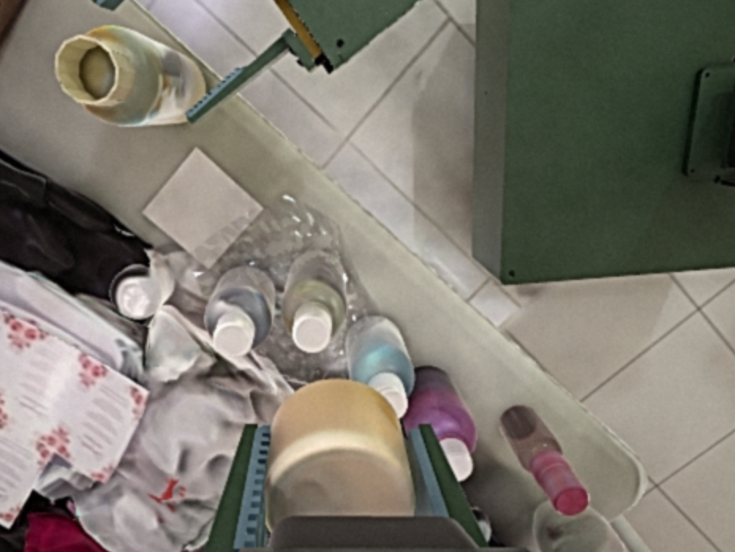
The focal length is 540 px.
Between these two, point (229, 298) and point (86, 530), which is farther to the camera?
point (86, 530)

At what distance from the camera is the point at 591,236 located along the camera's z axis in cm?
101.3

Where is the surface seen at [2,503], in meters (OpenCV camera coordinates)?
(-0.352, 0.220, 0.474)

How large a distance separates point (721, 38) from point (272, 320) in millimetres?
900

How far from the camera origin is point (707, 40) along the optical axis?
0.942 m

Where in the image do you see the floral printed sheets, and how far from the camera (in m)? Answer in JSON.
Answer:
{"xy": [67, 383], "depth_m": 0.452}

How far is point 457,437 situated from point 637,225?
0.718 m

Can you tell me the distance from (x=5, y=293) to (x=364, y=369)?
323 mm

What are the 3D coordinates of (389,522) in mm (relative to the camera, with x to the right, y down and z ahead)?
(3, 29, 62)

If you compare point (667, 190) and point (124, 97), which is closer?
point (124, 97)

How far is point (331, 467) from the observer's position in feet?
0.411

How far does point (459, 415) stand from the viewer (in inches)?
18.67

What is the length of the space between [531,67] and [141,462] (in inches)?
32.44

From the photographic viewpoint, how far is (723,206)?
3.350ft

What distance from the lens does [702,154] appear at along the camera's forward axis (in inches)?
38.43

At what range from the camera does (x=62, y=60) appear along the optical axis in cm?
28.4

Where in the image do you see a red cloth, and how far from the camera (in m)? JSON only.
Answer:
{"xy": [78, 551], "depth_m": 0.524}

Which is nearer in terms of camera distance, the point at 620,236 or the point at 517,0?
the point at 517,0

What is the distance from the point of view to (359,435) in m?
0.128
